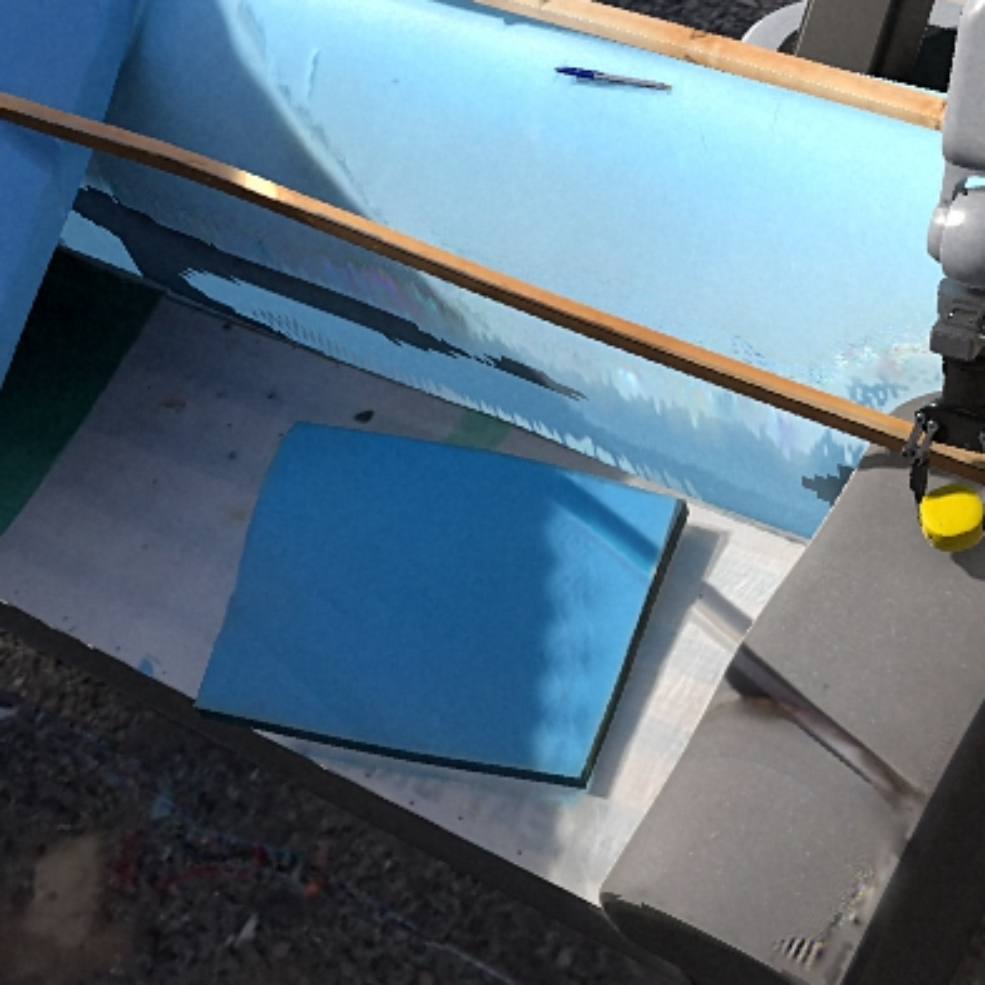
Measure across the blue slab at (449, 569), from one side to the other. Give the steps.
Physical size ≈ 41.4 cm
Edges: (407, 761), (476, 449)
Size in the image = √((476 − 407)² + (761 − 449)²) = 320 px
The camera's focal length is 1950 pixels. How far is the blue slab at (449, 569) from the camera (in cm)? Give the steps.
Distance from the camera = focal length × physical size / size in the image = 1950 × 41.4 / 320 = 252.3 cm
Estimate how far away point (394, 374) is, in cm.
277.1
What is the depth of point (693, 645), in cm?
238.4
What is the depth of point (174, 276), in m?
2.977
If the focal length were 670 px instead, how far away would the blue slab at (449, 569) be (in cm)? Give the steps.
Distance from the camera = focal length × physical size / size in the image = 670 × 41.4 / 320 = 86.7 cm
